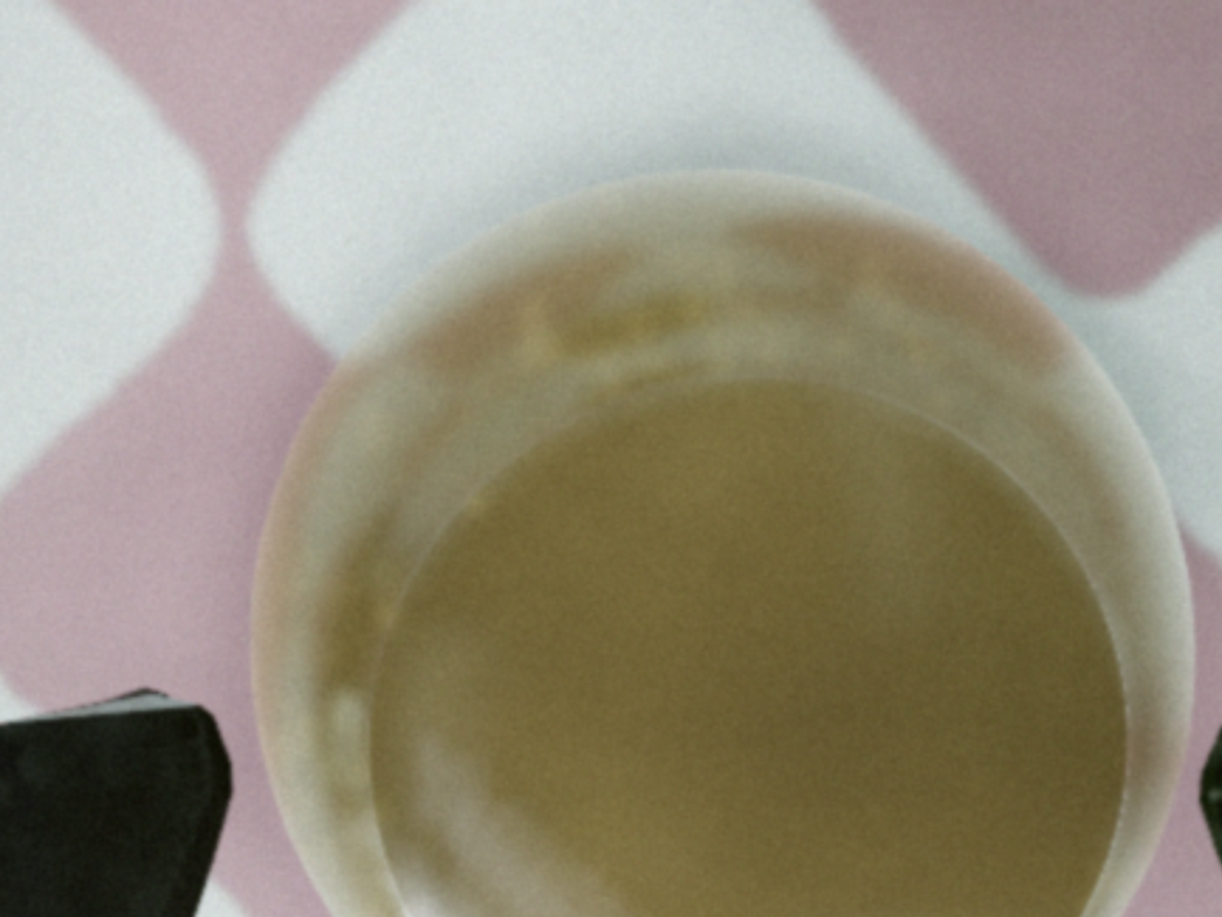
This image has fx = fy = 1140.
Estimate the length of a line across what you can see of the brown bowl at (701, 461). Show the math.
Actual size ≈ 9.1 cm
Edge pixels: (251, 626), (1193, 626)
Size in pixels = 1193 - 251 = 942 px
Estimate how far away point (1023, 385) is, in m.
0.104
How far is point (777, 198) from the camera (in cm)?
12.0
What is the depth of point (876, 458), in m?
0.095
